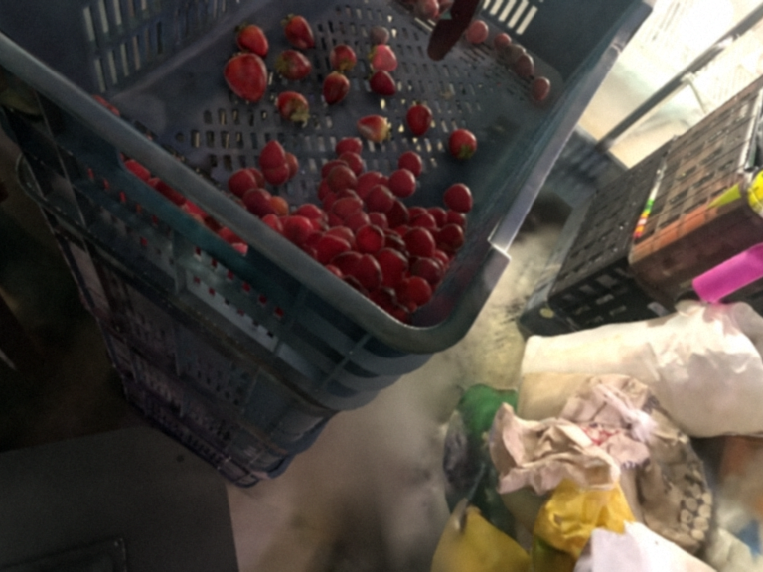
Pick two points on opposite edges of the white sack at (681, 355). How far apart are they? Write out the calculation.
Physical size: about 25.4 cm
Edge pixels: (667, 411), (697, 294)
Size in pixels = sqrt((697 - 667)^2 + (411 - 294)^2) = 121 px
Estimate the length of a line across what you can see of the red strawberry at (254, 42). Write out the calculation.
Physical size: about 4.4 cm
Edge pixels: (237, 25), (267, 55)
Size in pixels = sqrt((267 - 237)^2 + (55 - 25)^2) = 42 px
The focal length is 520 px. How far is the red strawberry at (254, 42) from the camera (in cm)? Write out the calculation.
Distance from the camera = focal length * physical size / size in pixels = 520 * 4.4 / 42 = 54.5 cm
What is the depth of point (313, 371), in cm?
43.4
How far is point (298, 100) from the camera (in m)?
0.536
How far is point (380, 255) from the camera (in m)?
0.456
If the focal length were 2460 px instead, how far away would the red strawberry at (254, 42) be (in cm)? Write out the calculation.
Distance from the camera = focal length * physical size / size in pixels = 2460 * 4.4 / 42 = 257.7 cm
